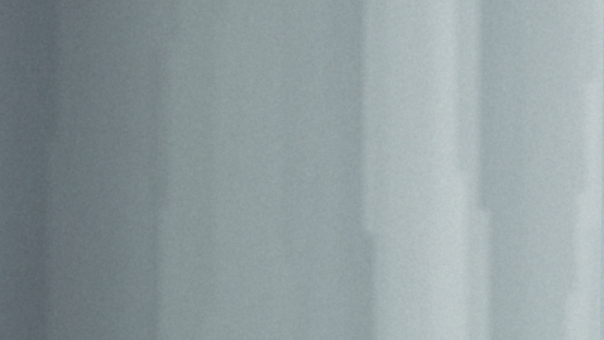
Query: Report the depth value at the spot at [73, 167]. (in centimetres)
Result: 8.5
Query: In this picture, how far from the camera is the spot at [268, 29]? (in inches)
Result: 3.1
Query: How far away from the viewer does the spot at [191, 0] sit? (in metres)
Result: 0.080
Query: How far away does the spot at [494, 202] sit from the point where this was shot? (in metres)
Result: 0.075
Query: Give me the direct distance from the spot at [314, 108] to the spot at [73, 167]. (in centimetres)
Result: 1.6
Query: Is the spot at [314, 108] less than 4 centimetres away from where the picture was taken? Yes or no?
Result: no
